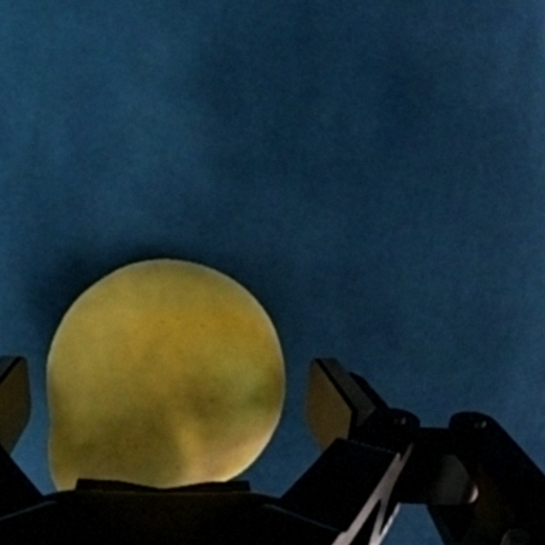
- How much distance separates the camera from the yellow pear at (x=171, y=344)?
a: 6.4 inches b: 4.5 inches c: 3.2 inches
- b
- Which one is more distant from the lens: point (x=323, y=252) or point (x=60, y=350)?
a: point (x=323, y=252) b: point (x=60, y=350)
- a
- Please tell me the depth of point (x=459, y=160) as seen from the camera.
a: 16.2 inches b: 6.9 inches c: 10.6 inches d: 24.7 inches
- b
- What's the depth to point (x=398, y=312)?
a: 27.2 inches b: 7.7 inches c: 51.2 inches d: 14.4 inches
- b
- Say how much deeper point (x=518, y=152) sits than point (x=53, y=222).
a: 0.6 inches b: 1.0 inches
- b
